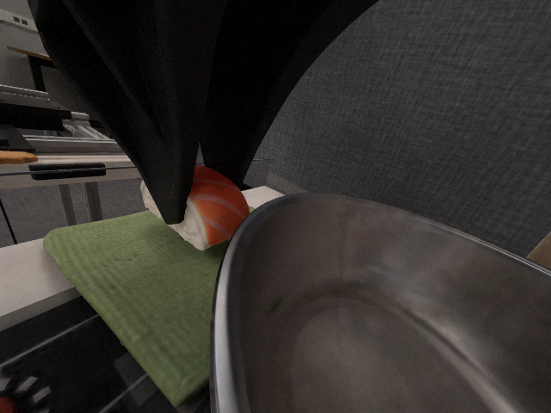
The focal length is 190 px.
- What depth does the camera see the surface at (420, 401) at? Measure in centimetres. Just the number.
= 6.5
- Find the real distance, not the image one, between the surface at (331, 370) and the surface at (452, 286). Measure in centimetres. Just the number.
= 7.0
- How far is the surface at (436, 135) located from the surface at (400, 323)? Measure in centimetres. Just the number.
= 20.4
- What is the distance between the camera and the surface at (331, 370)? Measure in centimetres. Just the number.
= 6.7
